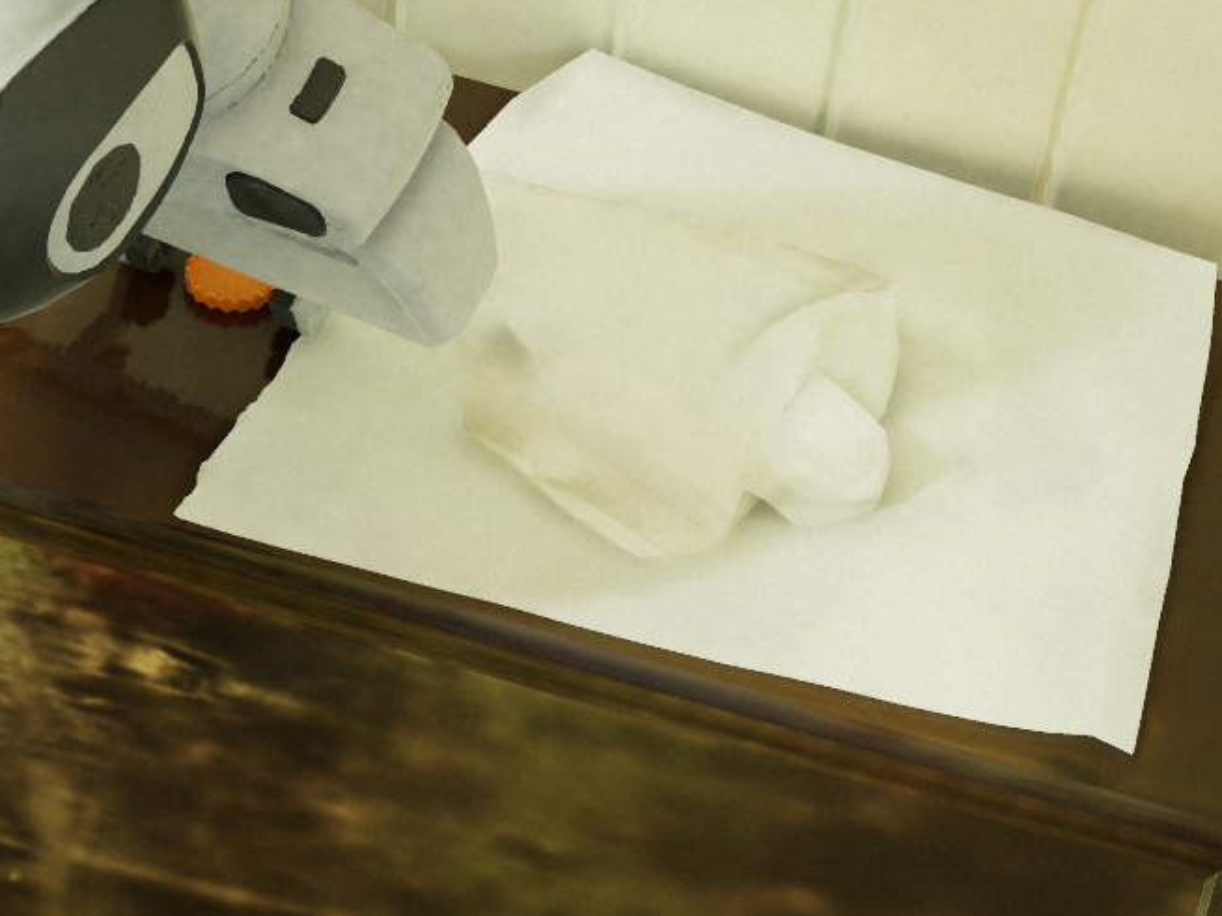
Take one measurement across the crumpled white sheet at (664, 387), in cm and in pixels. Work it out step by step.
Real size ~ 14.9 cm
Edge pixels: (464, 340), (885, 439)
Apparent size = sqrt((885 - 464)**2 + (439 - 340)**2) = 432 px
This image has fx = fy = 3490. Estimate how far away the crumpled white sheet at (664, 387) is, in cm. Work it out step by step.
Distance from the camera = focal length * real size / apparent size = 3490 * 14.9 / 432 = 120.4 cm
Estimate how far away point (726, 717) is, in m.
1.069
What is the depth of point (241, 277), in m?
1.177
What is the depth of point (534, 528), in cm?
111.1
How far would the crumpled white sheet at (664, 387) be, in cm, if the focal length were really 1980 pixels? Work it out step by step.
Distance from the camera = focal length * real size / apparent size = 1980 * 14.9 / 432 = 68.3 cm
